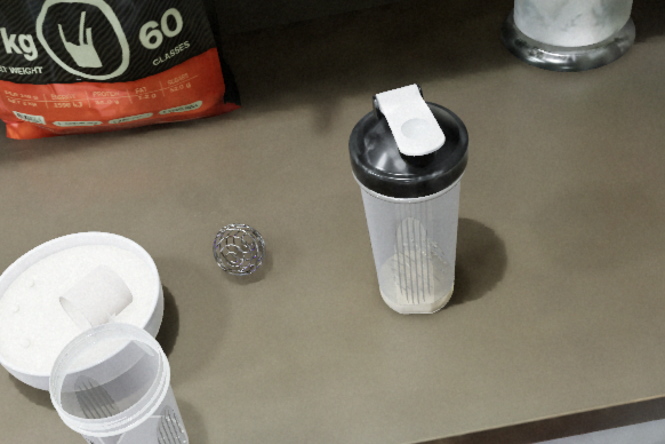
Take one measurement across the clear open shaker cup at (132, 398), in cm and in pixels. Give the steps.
Real span ≈ 8.5 cm
Opposite edges: (87, 441), (169, 363)
Span in pixels = √((169 - 87)² + (441 - 363)²) = 113 px
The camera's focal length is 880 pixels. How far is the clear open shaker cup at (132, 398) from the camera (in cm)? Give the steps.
Depth = focal length · real span / span in pixels = 880 · 8.5 / 113 = 66.2 cm
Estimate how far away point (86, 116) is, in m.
1.011
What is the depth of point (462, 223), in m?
0.896
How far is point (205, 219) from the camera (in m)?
0.947
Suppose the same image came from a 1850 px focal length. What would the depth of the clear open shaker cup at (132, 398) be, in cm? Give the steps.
Depth = focal length · real span / span in pixels = 1850 · 8.5 / 113 = 139.2 cm
